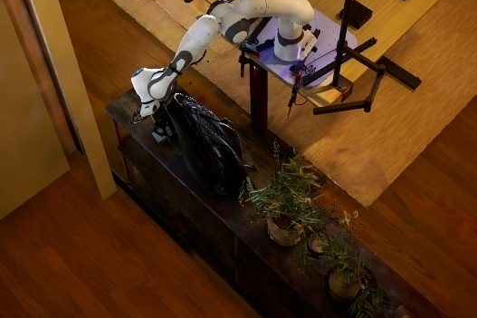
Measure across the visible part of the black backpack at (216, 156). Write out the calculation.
True size ≈ 50.2 cm
Edge pixels: (183, 95), (236, 194)
Size in pixels = √((236 - 183)² + (194 - 95)²) = 112 px
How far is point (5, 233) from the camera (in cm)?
370.7
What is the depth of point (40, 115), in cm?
345.6
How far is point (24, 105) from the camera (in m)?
3.32
